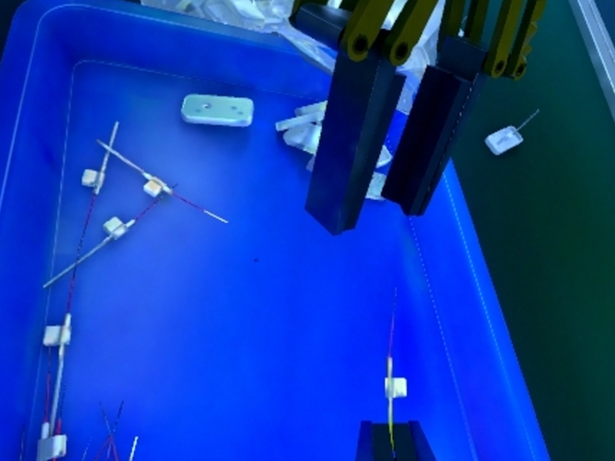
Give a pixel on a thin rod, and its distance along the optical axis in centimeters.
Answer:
[395,388], 19.8 centimeters

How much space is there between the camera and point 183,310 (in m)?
0.238

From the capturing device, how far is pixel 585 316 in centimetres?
35.7

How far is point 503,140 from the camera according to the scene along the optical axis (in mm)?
406

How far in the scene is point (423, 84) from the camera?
7.54 inches

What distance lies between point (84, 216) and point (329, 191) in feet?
0.446

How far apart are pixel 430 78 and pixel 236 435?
185 millimetres

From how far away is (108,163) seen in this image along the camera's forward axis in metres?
0.259

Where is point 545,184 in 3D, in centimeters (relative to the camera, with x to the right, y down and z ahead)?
(23.4, -4.5, 41.8)

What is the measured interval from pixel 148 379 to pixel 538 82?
0.509 meters

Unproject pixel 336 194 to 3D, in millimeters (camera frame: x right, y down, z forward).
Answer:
(12, -14, 177)

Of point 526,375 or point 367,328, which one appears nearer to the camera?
point 367,328

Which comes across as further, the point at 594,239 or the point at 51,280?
the point at 594,239

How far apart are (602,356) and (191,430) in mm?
314

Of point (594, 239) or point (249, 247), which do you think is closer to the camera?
point (249, 247)

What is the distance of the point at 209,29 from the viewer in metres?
0.289

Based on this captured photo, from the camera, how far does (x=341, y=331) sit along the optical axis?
0.855 feet

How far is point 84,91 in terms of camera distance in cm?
27.4
